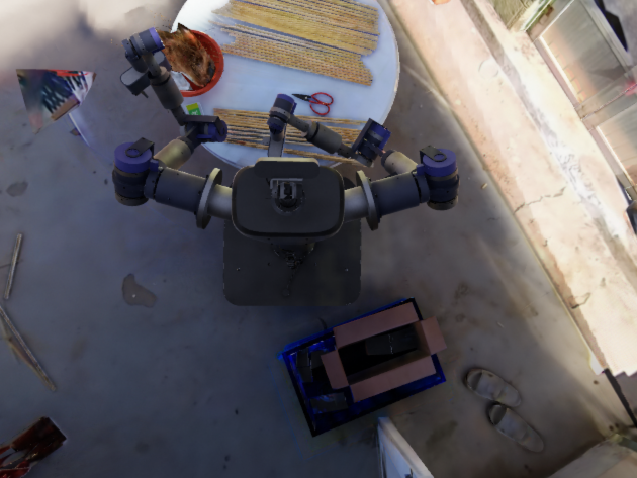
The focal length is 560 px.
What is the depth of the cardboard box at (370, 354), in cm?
242.5
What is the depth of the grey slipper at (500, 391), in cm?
272.5
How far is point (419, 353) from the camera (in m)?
2.567
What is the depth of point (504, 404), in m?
2.710
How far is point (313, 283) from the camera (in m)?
2.355
